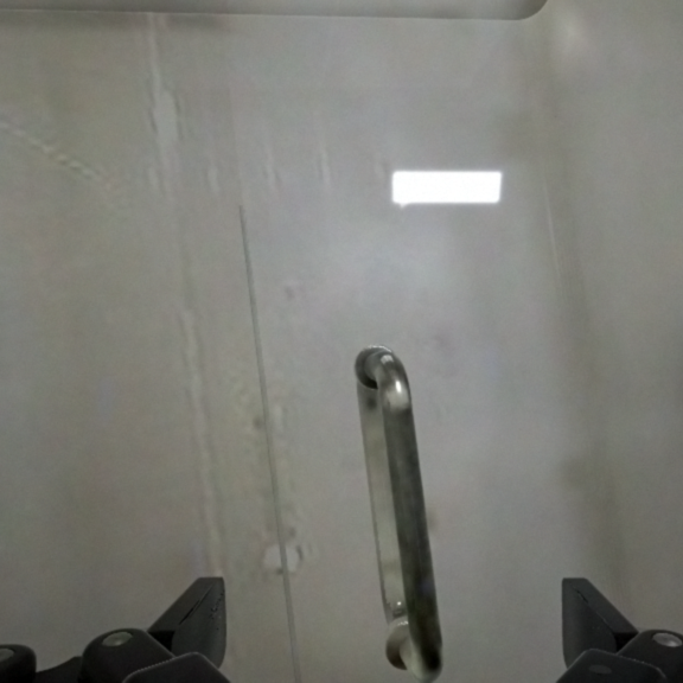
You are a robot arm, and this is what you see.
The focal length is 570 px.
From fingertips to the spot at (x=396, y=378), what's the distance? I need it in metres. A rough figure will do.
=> The spot at (x=396, y=378) lies roughly 0.22 metres from the fingertips.
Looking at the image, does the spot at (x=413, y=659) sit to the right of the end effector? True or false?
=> true
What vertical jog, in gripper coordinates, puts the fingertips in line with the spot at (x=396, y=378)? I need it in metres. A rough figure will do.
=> The TCP, moving up or down in the gripper frame to center on the spot at (x=396, y=378), needs to go 0.07 metres up.
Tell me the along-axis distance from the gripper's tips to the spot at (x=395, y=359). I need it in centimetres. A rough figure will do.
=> The axial distance from the jaws to the spot at (x=395, y=359) is 22 centimetres.
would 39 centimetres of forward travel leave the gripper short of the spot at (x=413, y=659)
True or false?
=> false
